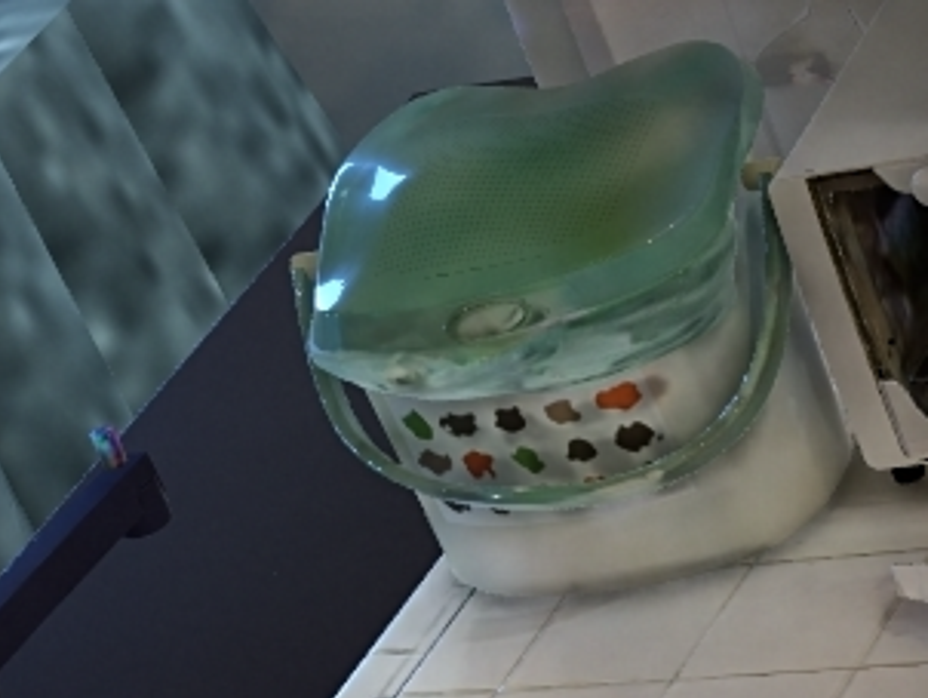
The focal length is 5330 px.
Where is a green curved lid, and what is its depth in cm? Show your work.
Pixel: (606, 302)
Endpoints: (502, 86), (626, 590)
Size in the image = sqrt((626 - 502)^2 + (590 - 86)^2) = 519 px
Physical size: about 29.0 cm
Depth = focal length * physical size / size in the image = 5330 * 29.0 / 519 = 297.8 cm
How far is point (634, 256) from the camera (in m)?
2.784
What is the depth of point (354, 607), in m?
3.549
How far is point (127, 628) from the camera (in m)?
3.655
